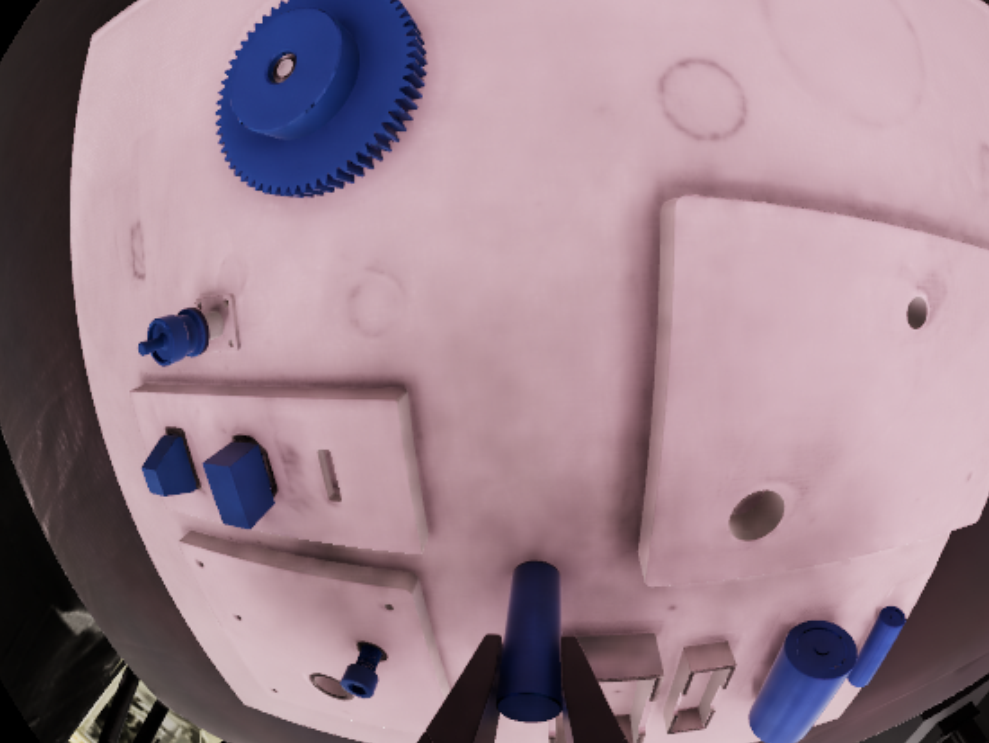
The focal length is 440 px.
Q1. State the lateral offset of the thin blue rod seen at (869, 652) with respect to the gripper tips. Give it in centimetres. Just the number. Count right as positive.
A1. +15.4

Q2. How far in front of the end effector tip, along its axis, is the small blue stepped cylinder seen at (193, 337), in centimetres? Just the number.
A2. 2.3

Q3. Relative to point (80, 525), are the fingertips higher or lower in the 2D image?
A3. lower

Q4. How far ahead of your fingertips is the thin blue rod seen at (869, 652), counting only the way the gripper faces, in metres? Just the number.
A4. 0.010

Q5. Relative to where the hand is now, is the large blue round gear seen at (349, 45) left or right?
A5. left

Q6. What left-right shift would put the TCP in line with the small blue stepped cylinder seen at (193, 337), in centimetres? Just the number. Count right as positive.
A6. -9.3

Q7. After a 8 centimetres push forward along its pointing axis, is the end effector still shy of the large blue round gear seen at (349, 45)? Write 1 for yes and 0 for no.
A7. 0

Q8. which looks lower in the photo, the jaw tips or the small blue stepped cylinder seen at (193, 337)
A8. the jaw tips

